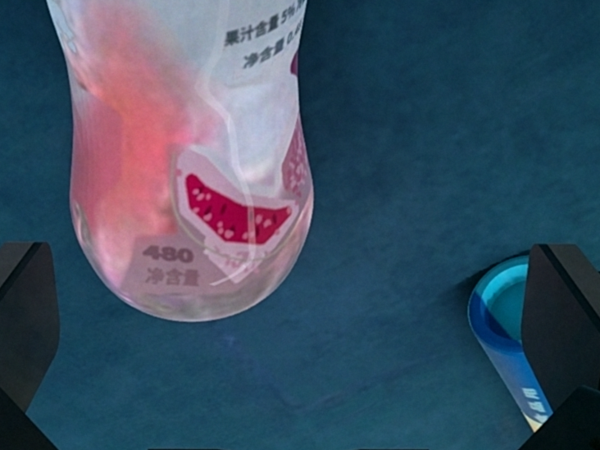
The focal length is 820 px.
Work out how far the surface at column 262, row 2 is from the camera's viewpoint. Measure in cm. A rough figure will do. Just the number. 17
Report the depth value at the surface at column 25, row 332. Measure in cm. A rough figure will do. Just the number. 13
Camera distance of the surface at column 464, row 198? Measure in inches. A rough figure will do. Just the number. 12
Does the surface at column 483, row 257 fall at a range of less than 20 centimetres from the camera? no
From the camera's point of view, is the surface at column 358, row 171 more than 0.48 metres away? no
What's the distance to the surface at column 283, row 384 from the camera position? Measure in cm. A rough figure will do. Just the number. 37
